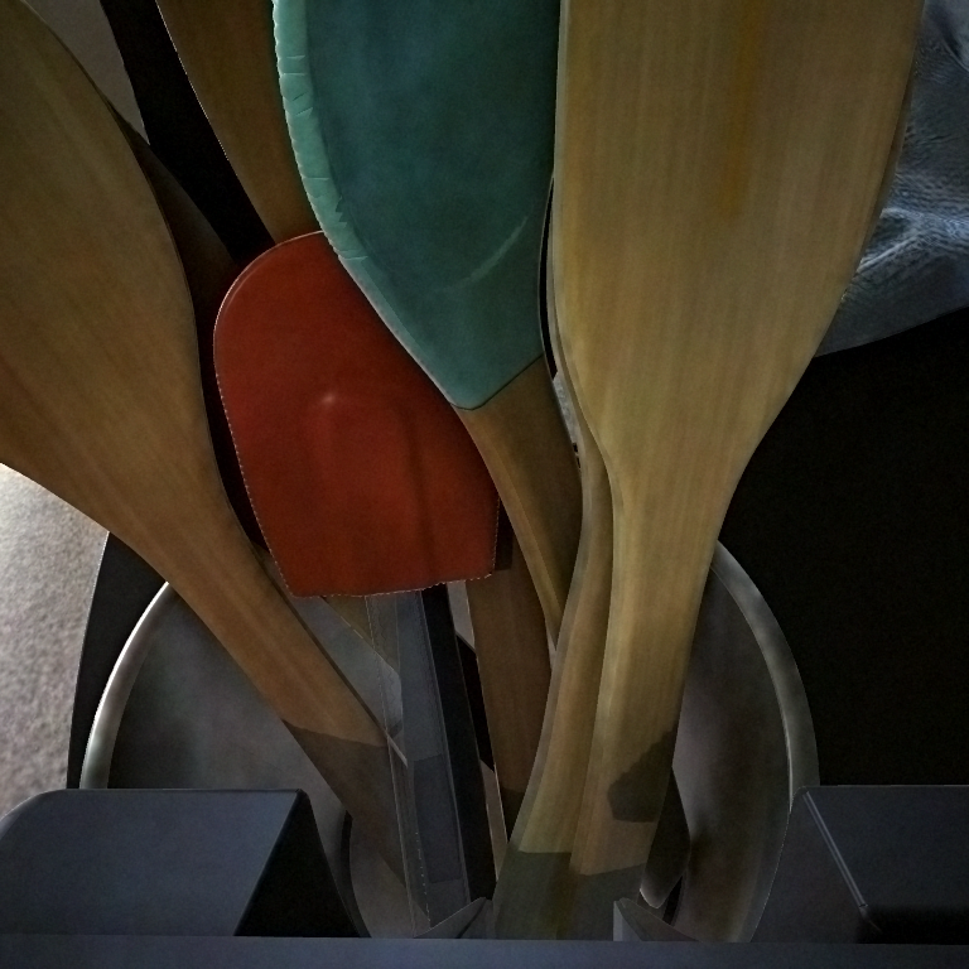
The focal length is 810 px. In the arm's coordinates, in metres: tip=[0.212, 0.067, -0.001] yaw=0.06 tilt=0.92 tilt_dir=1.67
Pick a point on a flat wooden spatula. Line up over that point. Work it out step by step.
Flat wooden spatula: pixel (679, 374)
Where the gripper would land: (573, 931)
Error right in the image ~ 0.028 m
Error up in the image ~ 0.079 m
Image right, in the arm's axes = (cos(yaw), sin(yaw)) = (cos(0.06), sin(0.06)) = (0.998, 0.060)
Image up, in the arm's axes = (-sin(yaw), cos(yaw)) = (-0.060, 0.998)
Move = error right * image right + error up * image up = 0.028 * (0.998, 0.060) + 0.079 * (-0.060, 0.998) = (0.023, 0.081) m
Target = tip + move = (0.212, 0.067) + (0.023, 0.081) = (0.235, 0.148) m
Distance to move = sqrt(0.023**2 + 0.081**2) = 0.084 m
Lined up already (within 0.02 m)? 0.084 >= 0.02, so no
